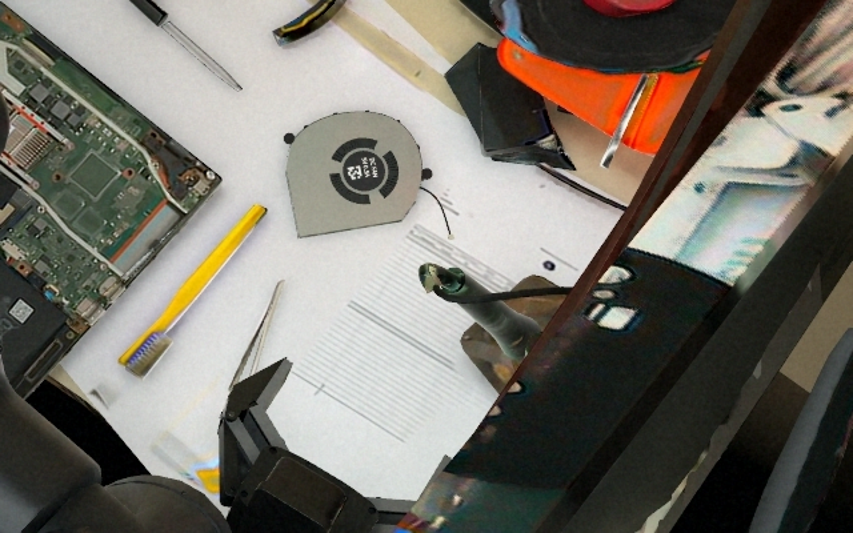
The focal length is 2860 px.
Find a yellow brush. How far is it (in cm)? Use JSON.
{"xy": [160, 343], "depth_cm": 183.1}
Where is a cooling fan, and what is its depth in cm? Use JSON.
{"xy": [343, 149], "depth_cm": 188.5}
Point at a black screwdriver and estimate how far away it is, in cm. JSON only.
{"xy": [155, 13], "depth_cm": 188.9}
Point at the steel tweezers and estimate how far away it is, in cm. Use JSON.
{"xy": [247, 353], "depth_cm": 184.0}
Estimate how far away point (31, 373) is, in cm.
181.1
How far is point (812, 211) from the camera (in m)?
1.86
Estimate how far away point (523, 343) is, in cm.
175.9
